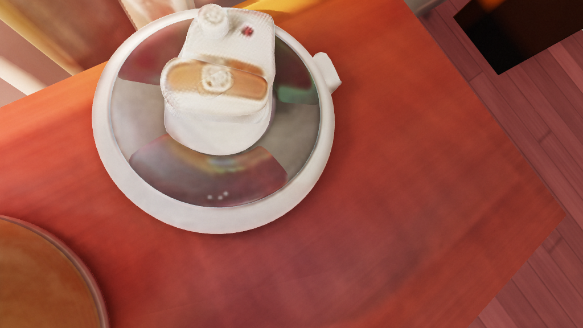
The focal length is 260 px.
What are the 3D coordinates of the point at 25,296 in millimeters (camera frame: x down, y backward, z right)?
(89, -177, -180)

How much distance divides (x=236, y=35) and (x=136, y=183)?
0.17 metres

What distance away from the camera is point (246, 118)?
10.02 inches

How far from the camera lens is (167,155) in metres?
0.25

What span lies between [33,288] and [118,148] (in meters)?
0.12

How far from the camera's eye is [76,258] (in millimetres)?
246

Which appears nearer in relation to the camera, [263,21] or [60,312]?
[60,312]

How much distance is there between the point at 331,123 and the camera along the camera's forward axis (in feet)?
1.00

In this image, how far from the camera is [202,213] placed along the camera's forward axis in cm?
25.4

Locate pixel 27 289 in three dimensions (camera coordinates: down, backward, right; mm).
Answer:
(87, -181, -183)

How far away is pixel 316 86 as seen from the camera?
0.990 ft

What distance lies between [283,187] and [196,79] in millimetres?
130

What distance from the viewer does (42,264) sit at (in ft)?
0.69

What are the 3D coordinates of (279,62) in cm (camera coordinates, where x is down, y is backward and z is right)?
(-11.3, -29.1, -1.4)

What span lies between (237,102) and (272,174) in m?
0.08

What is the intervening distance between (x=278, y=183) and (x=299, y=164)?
0.03 meters

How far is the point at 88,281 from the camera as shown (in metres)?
0.24

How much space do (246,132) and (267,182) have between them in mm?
54

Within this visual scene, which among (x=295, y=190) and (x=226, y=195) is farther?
(x=295, y=190)

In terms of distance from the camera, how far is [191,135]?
0.25 m
